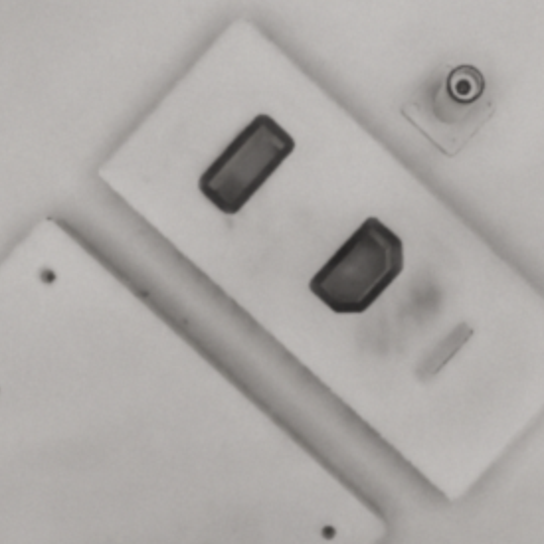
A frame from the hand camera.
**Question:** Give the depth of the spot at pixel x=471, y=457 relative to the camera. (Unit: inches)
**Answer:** 5.7 inches.

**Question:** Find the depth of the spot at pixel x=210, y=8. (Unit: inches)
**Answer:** 6.4 inches.

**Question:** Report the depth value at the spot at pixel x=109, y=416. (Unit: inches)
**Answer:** 5.9 inches.

